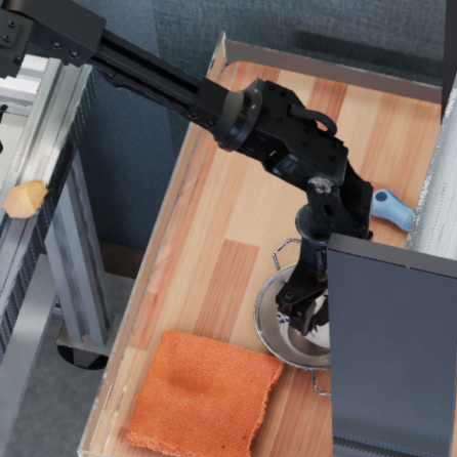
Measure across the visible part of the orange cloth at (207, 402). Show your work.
Actual size ≈ 10.2 cm
Endpoints: (142, 383), (263, 418)
Size in the image = √((263 - 142)² + (418 - 383)²) = 126 px
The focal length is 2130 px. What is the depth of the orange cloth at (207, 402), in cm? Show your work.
Depth = focal length × actual size / size in the image = 2130 × 10.2 / 126 = 172.4 cm
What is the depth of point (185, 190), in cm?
180.6
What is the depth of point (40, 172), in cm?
182.2
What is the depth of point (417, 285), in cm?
129.9
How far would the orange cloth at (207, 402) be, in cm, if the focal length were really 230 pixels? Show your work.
Depth = focal length × actual size / size in the image = 230 × 10.2 / 126 = 18.6 cm
